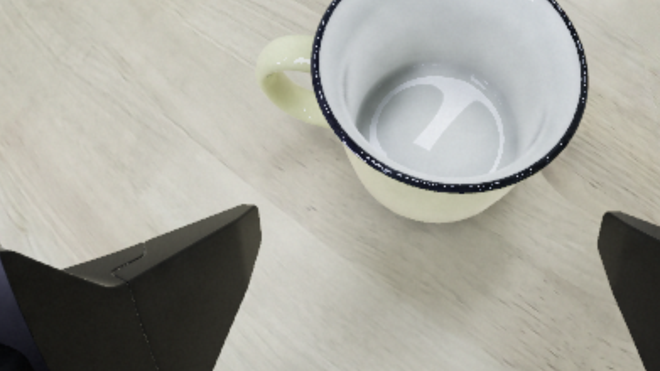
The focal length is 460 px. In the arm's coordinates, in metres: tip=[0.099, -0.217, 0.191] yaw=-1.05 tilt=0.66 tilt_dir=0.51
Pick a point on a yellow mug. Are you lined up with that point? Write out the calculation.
Yellow mug: pixel (414, 44)
Going straight down, the gripper lands at: (416, 268)
Offset right in the image ≈ -0.003 m
Offset up in the image ≈ 0.101 m
Image right, in the arm's axes = (cos(yaw), sin(yaw)) = (cos(-1.05), sin(-1.05)) = (0.498, -0.867)
Image up, in the arm's axes = (-sin(yaw), cos(yaw)) = (0.867, 0.498)
Move = offset right × image right + offset up × image up = -0.003 × (0.498, -0.867) + 0.101 × (0.867, 0.498) = (0.086, 0.053) m
Goal = tip + move = (0.099, -0.217) + (0.086, 0.053) = (0.185, -0.164) m
Length of the move = √(0.086² + 0.053²) = 0.101 m
Lined up (within 0.02 m)? 0.101 ≥ 0.02, so no
